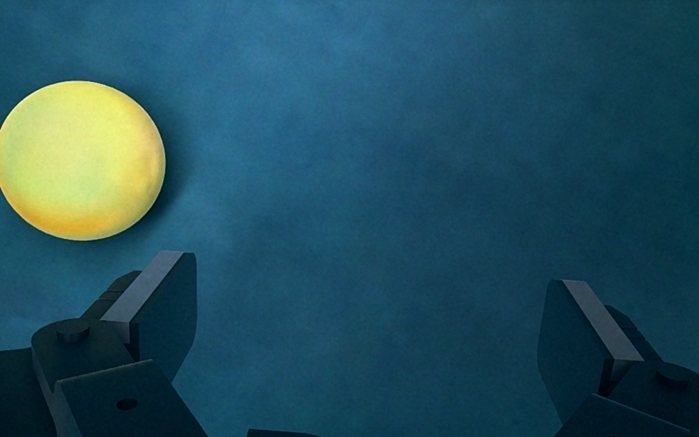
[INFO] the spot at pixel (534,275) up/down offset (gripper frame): Down 2.9 centimeters
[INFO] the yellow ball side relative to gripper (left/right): Left
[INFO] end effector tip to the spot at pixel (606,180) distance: 13.3 centimeters
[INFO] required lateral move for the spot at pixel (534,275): Right
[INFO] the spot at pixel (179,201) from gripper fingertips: 11.4 centimeters
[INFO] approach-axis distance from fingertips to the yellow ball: 5.2 centimeters
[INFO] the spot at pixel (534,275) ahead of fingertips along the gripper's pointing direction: 8.8 centimeters
